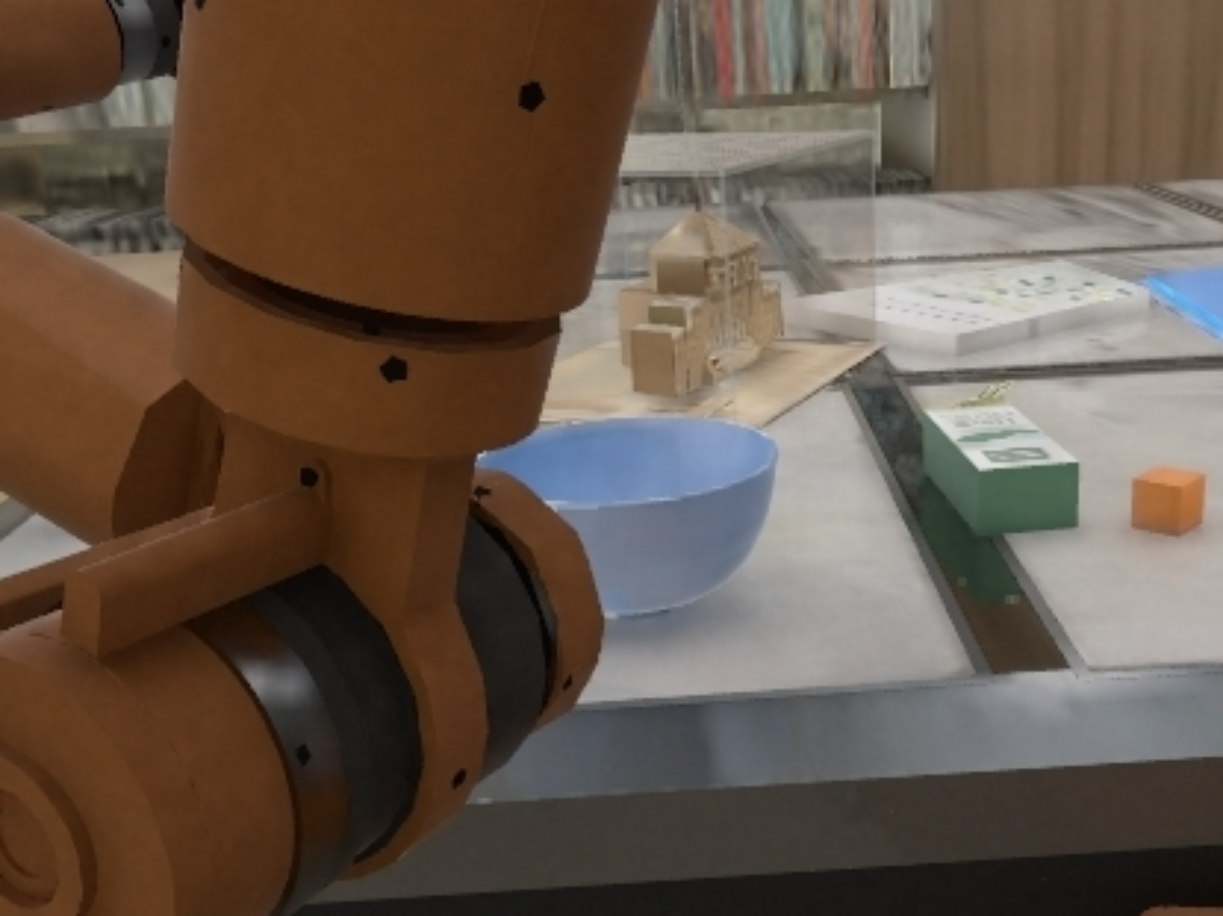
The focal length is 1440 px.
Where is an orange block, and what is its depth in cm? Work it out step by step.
Pixel: (1183, 493)
Edges: (1131, 500), (1205, 500)
Apparent size = 1205 - 1131 = 74 px
True size ≈ 4.0 cm
Distance from the camera = focal length * true size / apparent size = 1440 * 4.0 / 74 = 77.8 cm
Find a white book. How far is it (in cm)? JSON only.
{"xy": [1003, 296], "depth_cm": 134.0}
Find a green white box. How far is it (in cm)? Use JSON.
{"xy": [1012, 452], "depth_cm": 80.3}
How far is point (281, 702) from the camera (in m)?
0.27
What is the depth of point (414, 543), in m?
0.29
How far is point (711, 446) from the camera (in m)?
0.75
